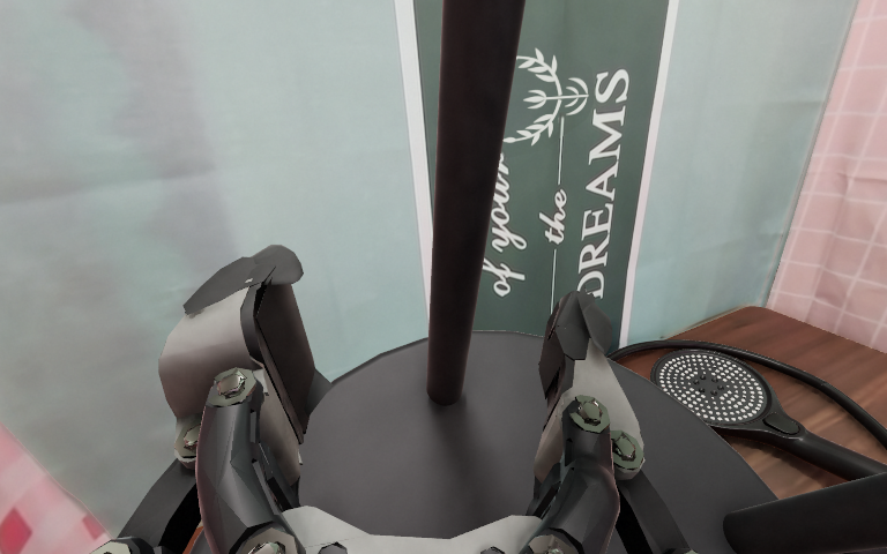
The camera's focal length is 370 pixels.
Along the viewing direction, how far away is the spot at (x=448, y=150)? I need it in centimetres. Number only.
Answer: 11.7
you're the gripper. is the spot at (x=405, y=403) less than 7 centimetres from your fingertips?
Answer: no
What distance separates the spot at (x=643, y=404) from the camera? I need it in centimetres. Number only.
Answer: 23.0
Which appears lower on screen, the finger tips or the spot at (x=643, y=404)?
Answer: the spot at (x=643, y=404)
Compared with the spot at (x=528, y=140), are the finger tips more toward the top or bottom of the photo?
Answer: bottom
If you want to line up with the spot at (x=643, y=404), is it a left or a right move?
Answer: right
